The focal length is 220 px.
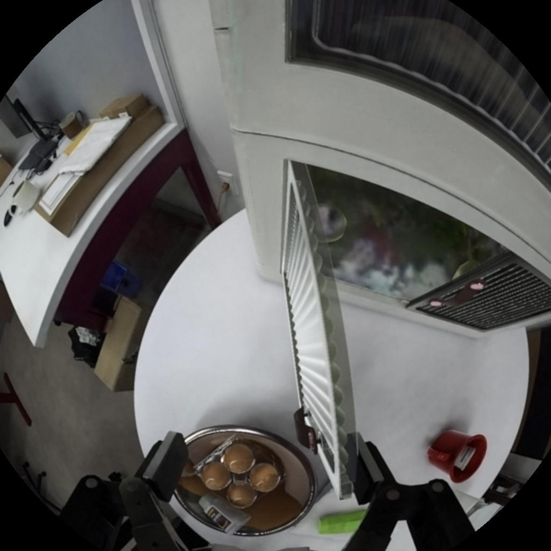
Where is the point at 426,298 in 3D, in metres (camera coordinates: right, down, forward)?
(0.194, 0.029, 0.241)

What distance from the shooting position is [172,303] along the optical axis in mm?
351

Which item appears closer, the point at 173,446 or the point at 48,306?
the point at 173,446

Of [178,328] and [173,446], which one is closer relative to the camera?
[173,446]

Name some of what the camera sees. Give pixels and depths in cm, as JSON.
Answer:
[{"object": "long cardboard box", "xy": [64, 197], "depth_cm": 34.6}, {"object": "folded cloth", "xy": [105, 133], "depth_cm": 39.6}, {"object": "cream mug", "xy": [33, 197], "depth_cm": 44.0}, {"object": "red mug", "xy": [444, 458], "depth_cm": 19.3}, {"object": "small carton", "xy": [109, 113], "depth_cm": 39.4}]

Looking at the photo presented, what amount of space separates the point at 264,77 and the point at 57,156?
3.908 ft

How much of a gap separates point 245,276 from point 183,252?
0.978 metres

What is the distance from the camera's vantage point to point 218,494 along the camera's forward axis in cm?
22.2

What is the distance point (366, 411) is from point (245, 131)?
38.3 cm

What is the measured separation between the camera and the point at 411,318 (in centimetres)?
32.4

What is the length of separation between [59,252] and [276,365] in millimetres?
597

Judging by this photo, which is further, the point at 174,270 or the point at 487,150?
the point at 174,270

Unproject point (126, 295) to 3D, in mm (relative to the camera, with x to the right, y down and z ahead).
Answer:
(-819, 108, 1044)

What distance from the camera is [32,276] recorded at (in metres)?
0.364

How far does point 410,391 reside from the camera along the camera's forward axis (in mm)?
294

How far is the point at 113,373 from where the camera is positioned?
21.60 inches

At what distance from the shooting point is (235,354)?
32.4 centimetres

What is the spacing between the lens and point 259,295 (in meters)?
0.356
